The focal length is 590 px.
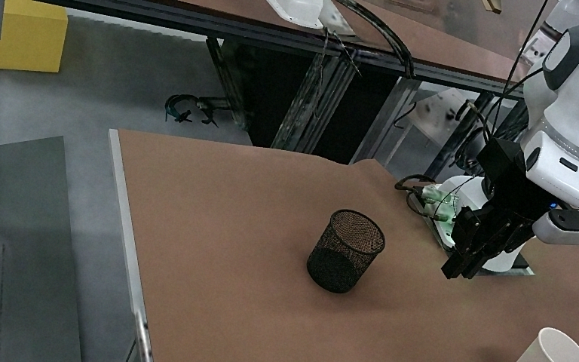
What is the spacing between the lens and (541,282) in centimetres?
113.2

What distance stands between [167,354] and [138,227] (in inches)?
8.05

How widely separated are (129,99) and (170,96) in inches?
7.49

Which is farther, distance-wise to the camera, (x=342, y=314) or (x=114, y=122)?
(x=114, y=122)

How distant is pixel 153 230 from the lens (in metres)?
0.83

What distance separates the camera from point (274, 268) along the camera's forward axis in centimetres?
86.8

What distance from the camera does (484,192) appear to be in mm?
1045

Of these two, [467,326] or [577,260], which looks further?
[577,260]

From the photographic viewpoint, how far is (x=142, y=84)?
2.47 m

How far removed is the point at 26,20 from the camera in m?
2.09

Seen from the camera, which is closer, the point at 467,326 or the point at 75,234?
the point at 467,326

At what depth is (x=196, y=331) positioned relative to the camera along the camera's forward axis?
731 millimetres

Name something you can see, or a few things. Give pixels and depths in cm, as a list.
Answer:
- black mesh pen holder [332,279]: 89.8 cm

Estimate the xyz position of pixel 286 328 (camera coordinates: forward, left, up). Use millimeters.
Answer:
(792, 4, -200)

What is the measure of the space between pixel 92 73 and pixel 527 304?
192.7 cm

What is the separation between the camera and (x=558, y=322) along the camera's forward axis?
1.05 m

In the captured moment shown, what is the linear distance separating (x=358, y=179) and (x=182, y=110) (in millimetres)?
1448

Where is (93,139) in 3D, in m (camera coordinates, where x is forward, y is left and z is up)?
(2.080, 0.698, 0.146)
